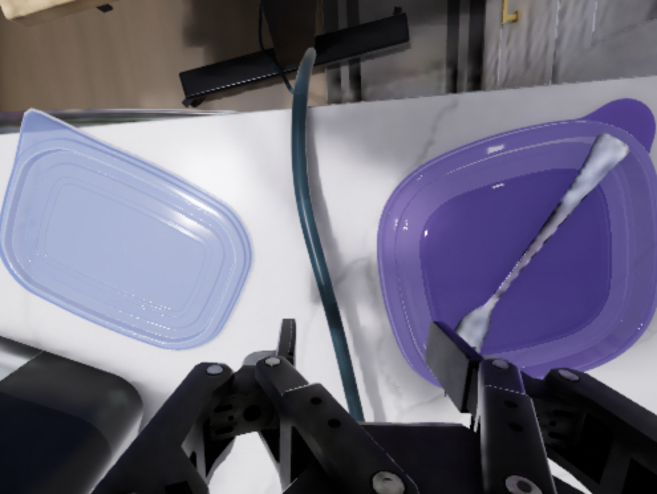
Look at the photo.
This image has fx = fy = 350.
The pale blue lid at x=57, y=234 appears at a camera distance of 21 cm.
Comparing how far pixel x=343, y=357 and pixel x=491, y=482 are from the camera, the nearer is pixel x=491, y=482.
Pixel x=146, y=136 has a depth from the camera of 21 cm.
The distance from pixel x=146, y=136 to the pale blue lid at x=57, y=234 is 9 cm.
